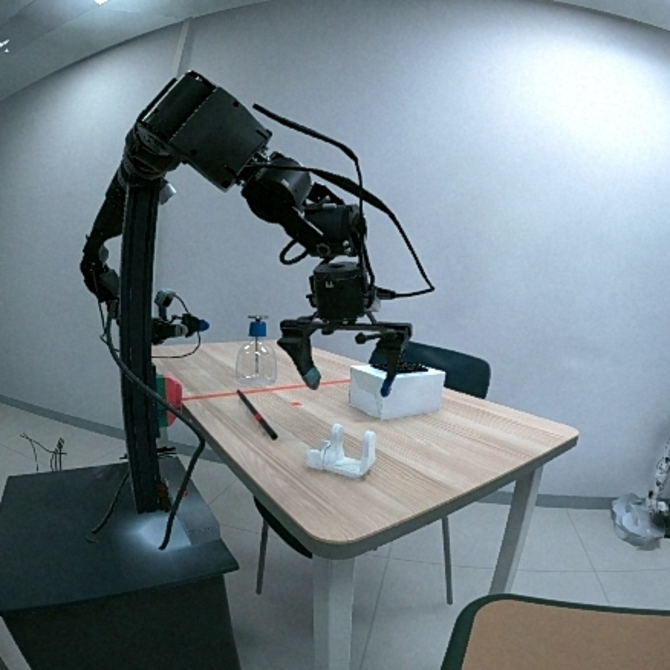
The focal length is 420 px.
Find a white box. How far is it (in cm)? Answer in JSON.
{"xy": [401, 398], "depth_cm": 76.5}
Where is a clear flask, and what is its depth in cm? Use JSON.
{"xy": [257, 363], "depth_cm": 87.2}
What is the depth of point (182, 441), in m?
2.070
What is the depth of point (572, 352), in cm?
168.9
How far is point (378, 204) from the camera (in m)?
0.429
